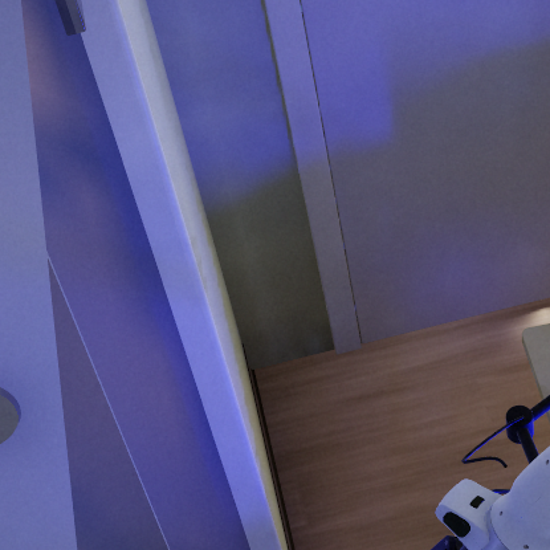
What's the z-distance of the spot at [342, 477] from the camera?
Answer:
Approximately 3.26 metres.
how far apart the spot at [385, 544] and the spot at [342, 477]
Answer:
It comes to 0.21 metres.
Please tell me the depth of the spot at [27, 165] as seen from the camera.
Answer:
Around 1.86 metres.
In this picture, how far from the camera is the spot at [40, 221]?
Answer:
Close to 1.94 metres.
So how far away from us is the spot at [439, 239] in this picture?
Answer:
Approximately 3.30 metres.
